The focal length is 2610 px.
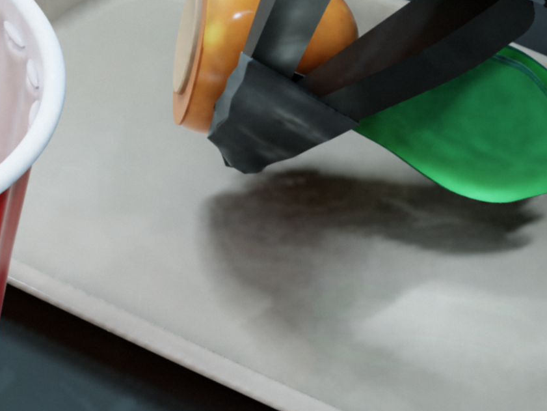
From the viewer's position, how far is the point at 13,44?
1.479ft

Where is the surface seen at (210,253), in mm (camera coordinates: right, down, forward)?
(-14, 10, 576)

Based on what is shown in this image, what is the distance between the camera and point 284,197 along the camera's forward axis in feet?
1.95

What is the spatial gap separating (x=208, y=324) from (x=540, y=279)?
0.08 meters

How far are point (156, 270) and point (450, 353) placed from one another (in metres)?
0.07

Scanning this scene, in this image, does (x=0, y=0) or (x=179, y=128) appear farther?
(x=179, y=128)

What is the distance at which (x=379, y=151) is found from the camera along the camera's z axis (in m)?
0.61

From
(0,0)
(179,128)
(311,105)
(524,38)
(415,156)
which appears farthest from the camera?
(524,38)

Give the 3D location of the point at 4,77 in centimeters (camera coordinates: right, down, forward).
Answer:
(-4.7, -2.2, 45.4)

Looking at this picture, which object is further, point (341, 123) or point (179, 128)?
point (179, 128)

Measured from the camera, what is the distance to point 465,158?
1.858 ft

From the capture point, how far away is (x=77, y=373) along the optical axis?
0.54 meters

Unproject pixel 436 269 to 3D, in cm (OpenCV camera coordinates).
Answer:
(3.6, 1.4, 58.1)

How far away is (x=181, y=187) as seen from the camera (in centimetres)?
59.2

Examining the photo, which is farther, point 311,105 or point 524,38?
point 524,38

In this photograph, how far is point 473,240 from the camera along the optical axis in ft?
1.94

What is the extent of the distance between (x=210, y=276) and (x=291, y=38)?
0.243ft

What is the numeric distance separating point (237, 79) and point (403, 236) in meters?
0.08

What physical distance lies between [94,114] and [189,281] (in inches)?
2.43

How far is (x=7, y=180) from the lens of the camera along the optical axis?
0.41 meters

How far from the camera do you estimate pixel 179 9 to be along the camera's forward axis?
25.63 inches

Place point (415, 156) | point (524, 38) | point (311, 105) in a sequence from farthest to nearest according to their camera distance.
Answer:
point (524, 38)
point (415, 156)
point (311, 105)

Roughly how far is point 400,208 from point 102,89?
78 mm
